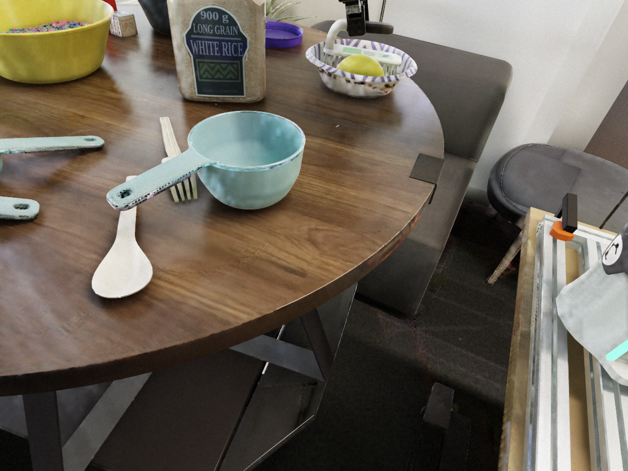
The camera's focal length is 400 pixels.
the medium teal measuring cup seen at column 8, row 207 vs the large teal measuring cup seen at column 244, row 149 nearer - The medium teal measuring cup
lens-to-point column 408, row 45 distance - 176.8 centimeters
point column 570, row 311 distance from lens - 51.5 centimeters
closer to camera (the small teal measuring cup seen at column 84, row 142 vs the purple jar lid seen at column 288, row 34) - The small teal measuring cup
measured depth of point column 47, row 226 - 30.7 centimeters
